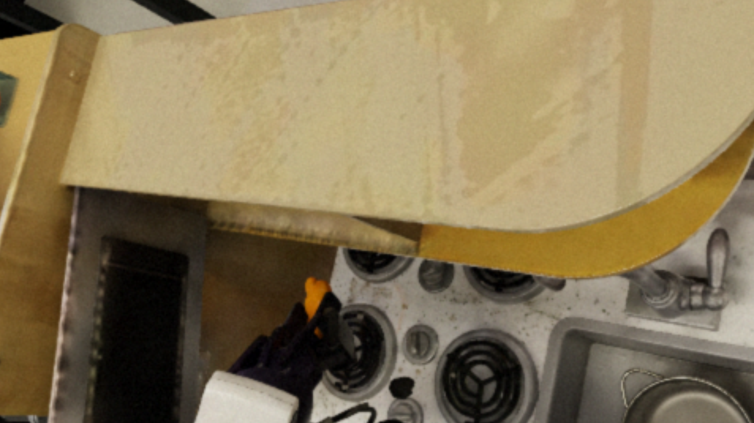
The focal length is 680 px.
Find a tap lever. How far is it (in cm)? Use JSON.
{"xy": [716, 272], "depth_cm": 64.3}
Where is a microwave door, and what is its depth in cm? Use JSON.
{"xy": [127, 299], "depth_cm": 68.4}
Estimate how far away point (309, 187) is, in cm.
46.1
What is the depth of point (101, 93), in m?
0.65
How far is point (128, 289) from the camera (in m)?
0.69
